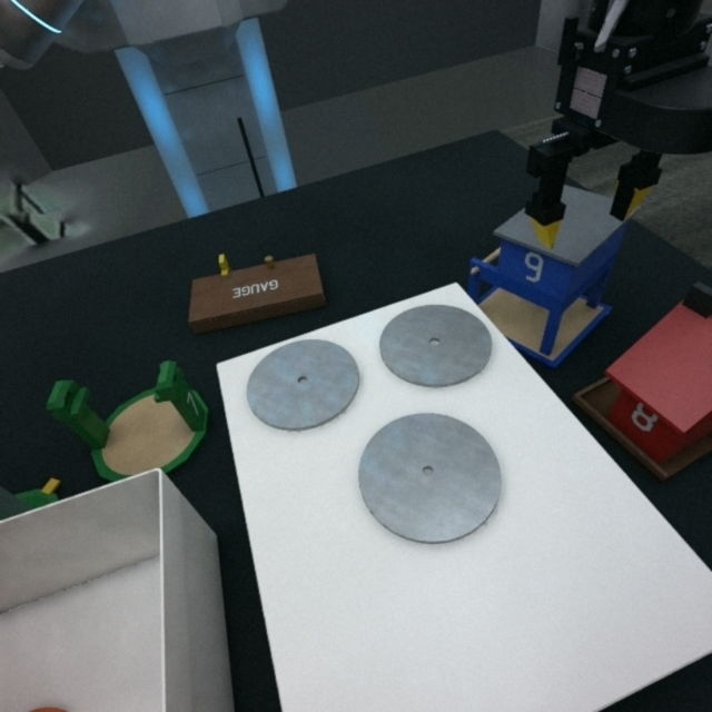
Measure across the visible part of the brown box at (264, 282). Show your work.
Physical span ≈ 21.6 cm
Endpoints: (190, 299), (318, 271)
Span in the image = sqrt((318 - 190)^2 + (299 - 271)^2) = 131 px
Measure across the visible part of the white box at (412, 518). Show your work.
Physical span ≈ 28.5 cm
Endpoints: (251, 549), (628, 477)
Span in the image = sqrt((628 - 251)^2 + (549 - 477)^2) = 384 px
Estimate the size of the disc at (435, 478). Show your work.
Physical span ≈ 10.9 cm
Endpoints: (358, 478), (500, 478)
Span in the image = 500 - 358 = 142 px
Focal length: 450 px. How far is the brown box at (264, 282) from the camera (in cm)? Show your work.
Distance = focal length * physical span / span in the image = 450 * 21.6 / 131 = 74.2 cm
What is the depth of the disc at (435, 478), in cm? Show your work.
Distance = focal length * physical span / span in the image = 450 * 10.9 / 142 = 34.5 cm
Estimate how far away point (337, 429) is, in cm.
39.3
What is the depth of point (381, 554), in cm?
31.7
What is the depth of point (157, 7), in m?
0.826
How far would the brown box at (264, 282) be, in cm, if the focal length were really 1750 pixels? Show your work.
Distance = focal length * physical span / span in the image = 1750 * 21.6 / 131 = 288.5 cm
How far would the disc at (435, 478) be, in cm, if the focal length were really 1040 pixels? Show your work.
Distance = focal length * physical span / span in the image = 1040 * 10.9 / 142 = 79.8 cm
